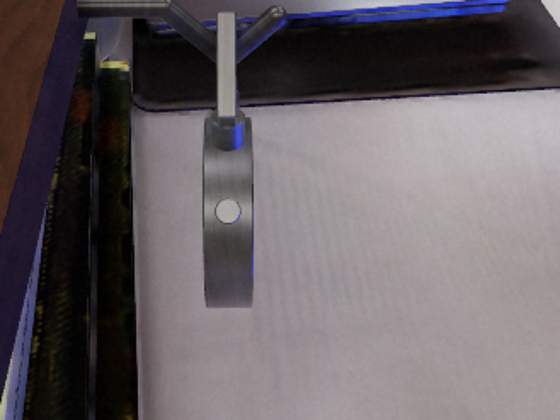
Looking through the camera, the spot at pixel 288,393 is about 340 millimeters away.
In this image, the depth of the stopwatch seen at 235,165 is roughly 164 millimeters.
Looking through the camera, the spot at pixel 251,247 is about 163 millimeters away.
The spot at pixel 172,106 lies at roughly 469 millimeters from the camera.
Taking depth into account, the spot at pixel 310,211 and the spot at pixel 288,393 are 107 millimeters apart.
